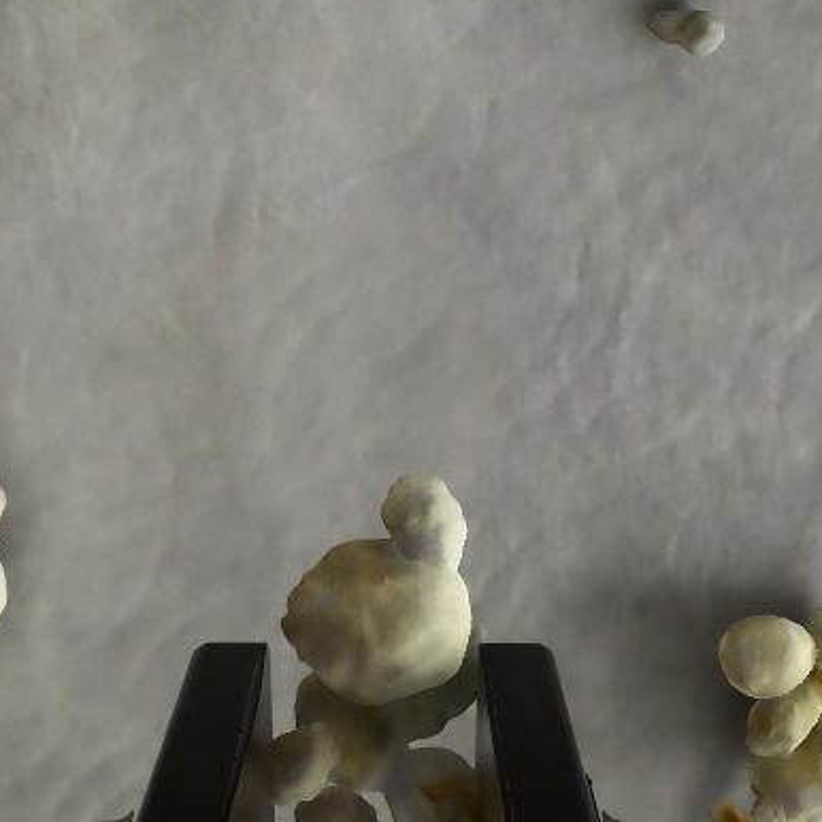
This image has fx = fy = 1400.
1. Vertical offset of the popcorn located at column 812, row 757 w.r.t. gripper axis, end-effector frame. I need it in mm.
35 mm down
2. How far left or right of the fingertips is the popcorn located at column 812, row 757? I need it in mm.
61 mm to the right
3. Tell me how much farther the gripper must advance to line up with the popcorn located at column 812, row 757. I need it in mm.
62 mm
